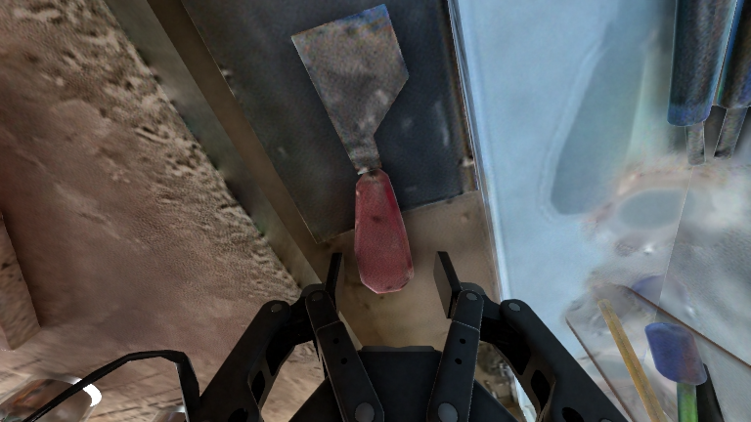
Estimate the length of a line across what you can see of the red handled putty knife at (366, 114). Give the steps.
Physical size ≈ 14.0 cm
Opposite edges: (339, 18), (413, 277)
Apparent size = √((413 − 339)² + (277 − 18)²) = 269 px
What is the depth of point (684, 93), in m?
0.108
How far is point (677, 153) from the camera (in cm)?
13.6
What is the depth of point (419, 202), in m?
0.154
